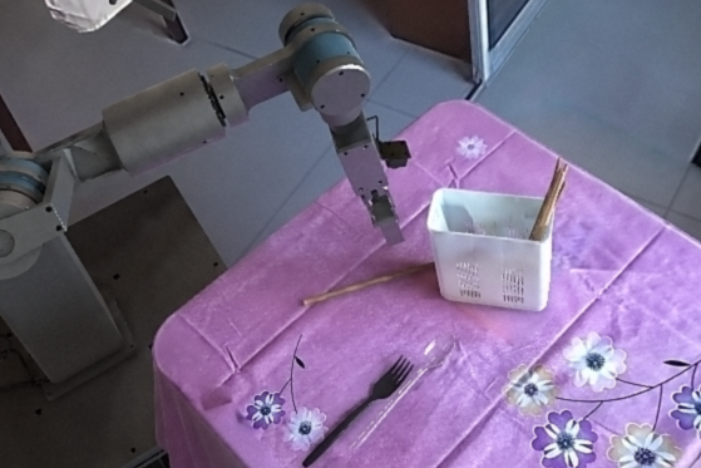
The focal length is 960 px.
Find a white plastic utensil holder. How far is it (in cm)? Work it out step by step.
Position in the image: (524, 259)
Endpoints: (431, 243), (550, 255)
Span in pixels = √((550 − 431)² + (255 − 243)²) = 120 px
Real span ≈ 14.4 cm
Depth = focal length × real span ÷ span in pixels = 960 × 14.4 ÷ 120 = 115.2 cm
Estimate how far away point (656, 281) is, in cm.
125.2
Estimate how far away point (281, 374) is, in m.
1.230
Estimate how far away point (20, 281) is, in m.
1.527
